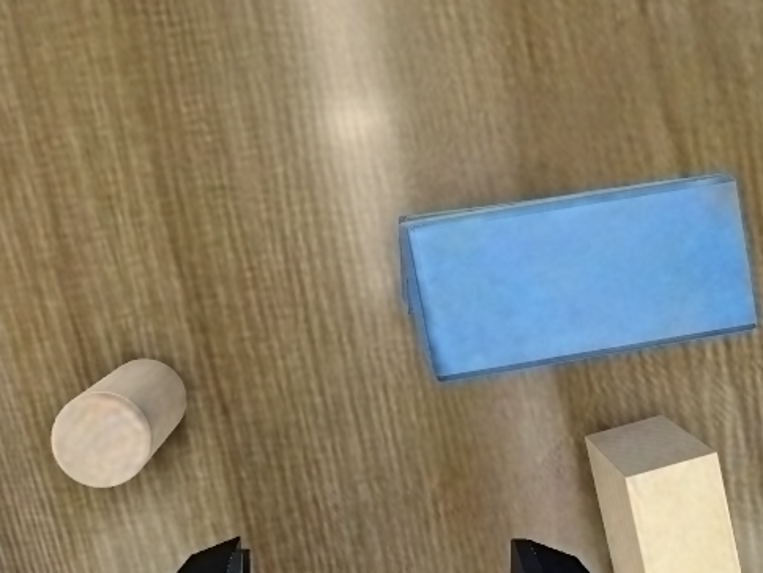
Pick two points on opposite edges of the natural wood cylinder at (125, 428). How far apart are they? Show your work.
True size ~ 2.7 cm
Edges: (87, 389), (152, 455)
Apparent size = sqrt((152 - 87)**2 + (455 - 389)**2) = 93 px
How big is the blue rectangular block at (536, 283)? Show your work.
True size ~ 6.0 cm
Edges: (413, 304), (745, 248)
Apparent size = sqrt((745 - 413)**2 + (304 - 248)**2) = 337 px
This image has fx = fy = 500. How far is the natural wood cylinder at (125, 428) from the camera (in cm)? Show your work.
Depth = focal length * true size / apparent size = 500 * 2.7 / 93 = 14.5 cm
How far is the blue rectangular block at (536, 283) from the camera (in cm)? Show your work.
Depth = focal length * true size / apparent size = 500 * 6.0 / 337 = 8.9 cm
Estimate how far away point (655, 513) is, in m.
0.155
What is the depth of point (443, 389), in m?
0.181
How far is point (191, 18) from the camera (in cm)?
17.1
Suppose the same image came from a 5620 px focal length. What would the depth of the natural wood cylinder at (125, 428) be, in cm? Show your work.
Depth = focal length * true size / apparent size = 5620 * 2.7 / 93 = 163.2 cm
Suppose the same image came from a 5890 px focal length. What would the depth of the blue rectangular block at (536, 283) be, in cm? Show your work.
Depth = focal length * true size / apparent size = 5890 * 6.0 / 337 = 104.9 cm
